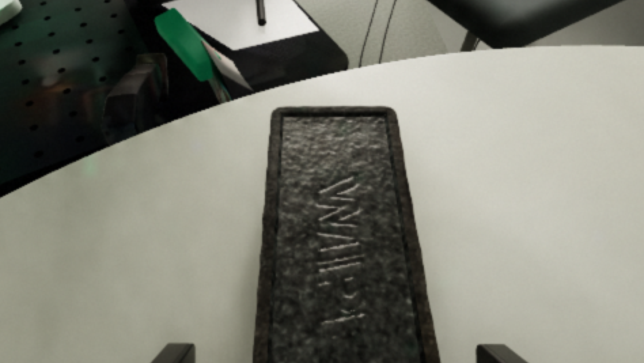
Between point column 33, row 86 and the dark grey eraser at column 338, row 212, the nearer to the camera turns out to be the dark grey eraser at column 338, row 212.
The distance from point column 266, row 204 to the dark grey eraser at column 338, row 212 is 0.9 inches.
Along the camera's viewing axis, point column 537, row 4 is 24.1 inches out.
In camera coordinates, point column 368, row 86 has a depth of 8.0 inches.
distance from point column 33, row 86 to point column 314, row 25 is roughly 8.8 inches
